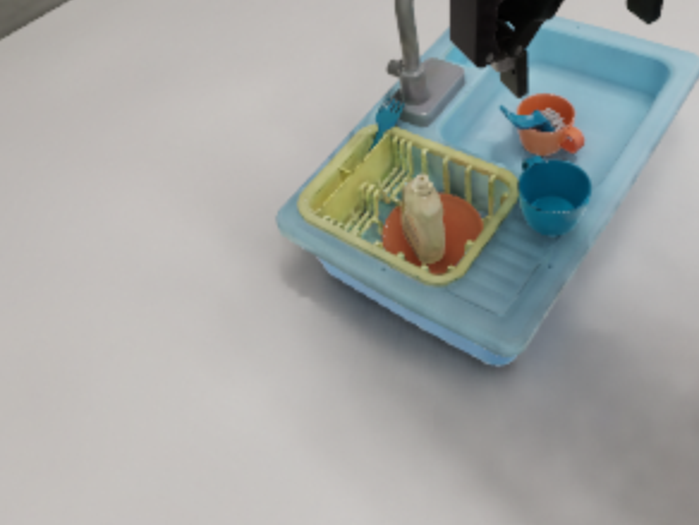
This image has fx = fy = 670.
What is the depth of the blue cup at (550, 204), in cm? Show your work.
Physical size ≈ 6.5 cm
Edges: (546, 234), (558, 160)
Apparent size = sqrt((558 - 546)^2 + (234 - 160)^2) = 75 px
Distance = focal length * physical size / apparent size = 670 * 6.5 / 75 = 58.1 cm
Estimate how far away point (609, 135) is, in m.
0.70
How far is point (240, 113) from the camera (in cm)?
90.1
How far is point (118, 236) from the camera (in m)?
0.81
